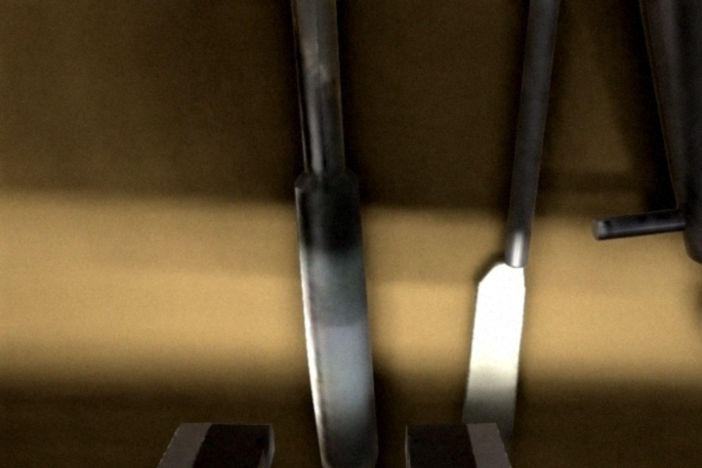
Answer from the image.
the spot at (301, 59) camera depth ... 13 cm
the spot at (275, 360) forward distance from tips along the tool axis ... 5 cm
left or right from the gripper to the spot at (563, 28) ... right
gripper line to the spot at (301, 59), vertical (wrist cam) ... up 6 cm
